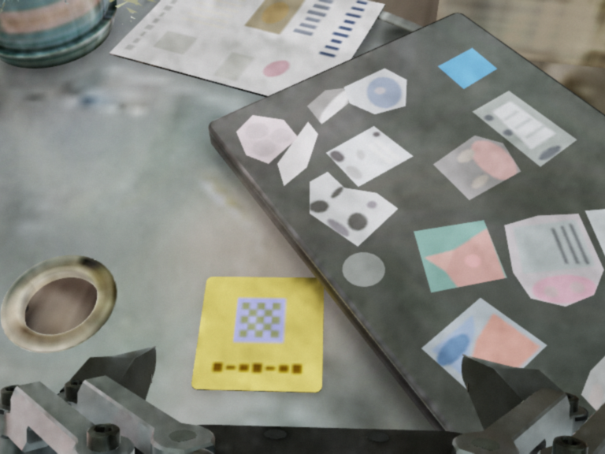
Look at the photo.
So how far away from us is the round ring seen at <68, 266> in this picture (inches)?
Approximately 18.7 inches
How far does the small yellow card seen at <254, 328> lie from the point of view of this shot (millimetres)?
Approximately 440 millimetres
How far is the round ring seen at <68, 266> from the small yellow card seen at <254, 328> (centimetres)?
Approximately 14.0 centimetres
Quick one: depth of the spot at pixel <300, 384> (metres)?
Approximately 0.415 metres
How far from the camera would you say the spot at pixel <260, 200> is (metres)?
Approximately 0.486 metres
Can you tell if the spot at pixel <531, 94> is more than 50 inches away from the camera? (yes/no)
No
